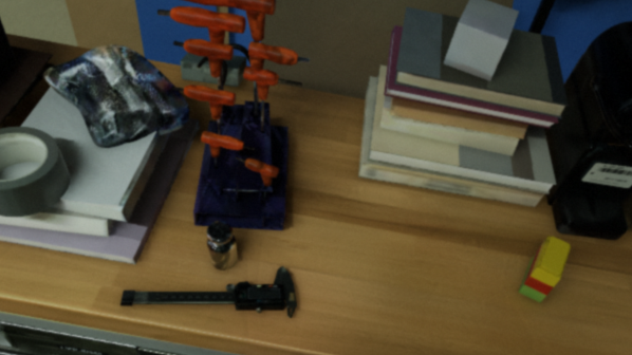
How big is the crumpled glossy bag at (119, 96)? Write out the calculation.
True span ≈ 13.0 cm
Edge pixels: (86, 52), (149, 134)
Span in pixels = √((149 − 86)² + (134 − 52)²) = 103 px
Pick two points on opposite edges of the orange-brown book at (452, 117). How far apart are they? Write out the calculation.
True span ≈ 20.0 cm
Edge pixels: (390, 105), (525, 132)
Span in pixels = √((525 − 390)² + (132 − 105)²) = 138 px
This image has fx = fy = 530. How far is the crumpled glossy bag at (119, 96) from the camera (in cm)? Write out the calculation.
Depth = focal length × true span / span in pixels = 530 × 13.0 / 103 = 66.9 cm
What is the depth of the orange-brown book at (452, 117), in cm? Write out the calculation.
Depth = focal length × true span / span in pixels = 530 × 20.0 / 138 = 76.8 cm
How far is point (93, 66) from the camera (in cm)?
69.9
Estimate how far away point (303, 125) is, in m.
0.888
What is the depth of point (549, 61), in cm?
78.5
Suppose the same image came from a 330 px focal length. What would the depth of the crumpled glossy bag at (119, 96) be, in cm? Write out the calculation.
Depth = focal length × true span / span in pixels = 330 × 13.0 / 103 = 41.7 cm
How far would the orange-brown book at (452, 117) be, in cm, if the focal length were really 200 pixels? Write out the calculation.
Depth = focal length × true span / span in pixels = 200 × 20.0 / 138 = 29.0 cm
